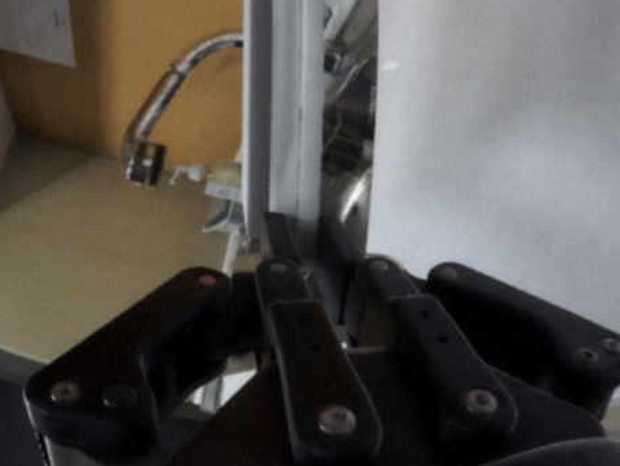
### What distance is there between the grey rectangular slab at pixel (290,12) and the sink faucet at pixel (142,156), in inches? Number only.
19.2

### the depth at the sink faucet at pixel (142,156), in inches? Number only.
23.2

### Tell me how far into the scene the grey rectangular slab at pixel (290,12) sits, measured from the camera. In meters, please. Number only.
0.145

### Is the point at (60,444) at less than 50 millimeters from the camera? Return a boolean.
False

